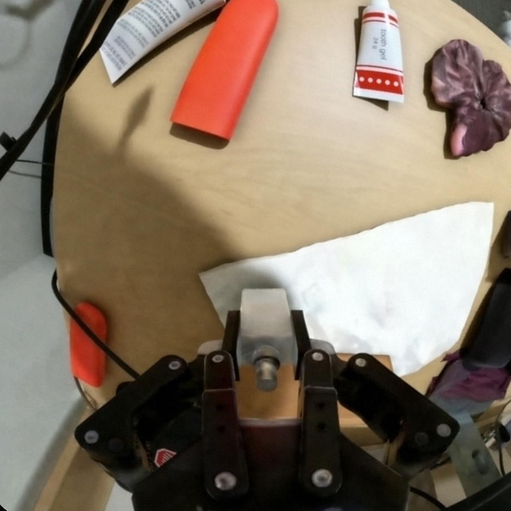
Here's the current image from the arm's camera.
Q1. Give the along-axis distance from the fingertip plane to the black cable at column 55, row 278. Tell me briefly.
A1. 0.060m along the approach axis.

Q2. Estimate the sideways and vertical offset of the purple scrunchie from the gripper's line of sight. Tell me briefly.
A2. 0.143m right and 0.176m up to line up with the purple scrunchie.

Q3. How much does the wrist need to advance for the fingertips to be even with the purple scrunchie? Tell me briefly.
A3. Roughly 0.026m ahead of the tips.

